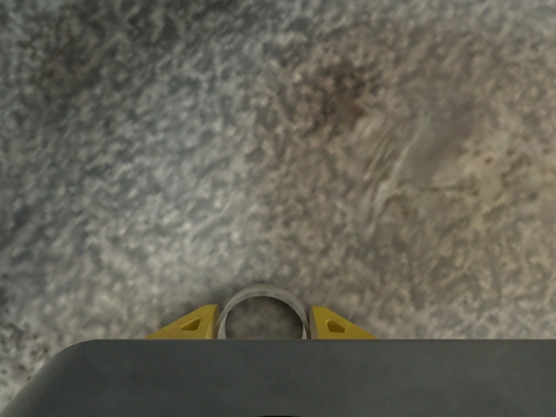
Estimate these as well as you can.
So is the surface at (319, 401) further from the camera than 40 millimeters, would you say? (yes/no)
no
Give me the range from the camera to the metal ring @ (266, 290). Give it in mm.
111 millimeters
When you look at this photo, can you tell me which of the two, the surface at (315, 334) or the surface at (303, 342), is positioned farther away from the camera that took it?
the surface at (315, 334)
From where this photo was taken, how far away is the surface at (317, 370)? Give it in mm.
18 millimeters
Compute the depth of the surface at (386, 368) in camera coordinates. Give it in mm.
18 millimeters
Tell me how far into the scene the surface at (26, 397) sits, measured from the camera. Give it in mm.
17 millimeters
